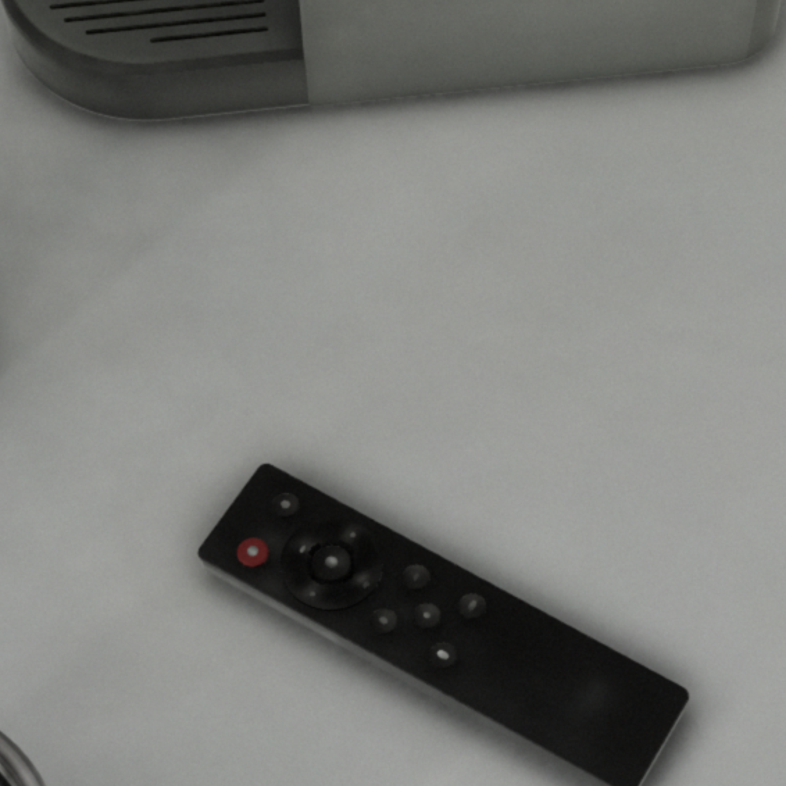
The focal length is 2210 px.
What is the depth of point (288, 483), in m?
0.690
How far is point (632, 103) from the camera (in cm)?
78.4
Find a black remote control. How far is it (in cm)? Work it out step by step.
Location: (361, 577)
Opposite edges: (227, 509), (661, 749)
Size in the image = sqrt((661 - 227)^2 + (749 - 509)^2) = 496 px
Physical size ≈ 15.2 cm
Distance = focal length * physical size / size in the image = 2210 * 15.2 / 496 = 67.7 cm
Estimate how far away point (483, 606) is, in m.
0.665
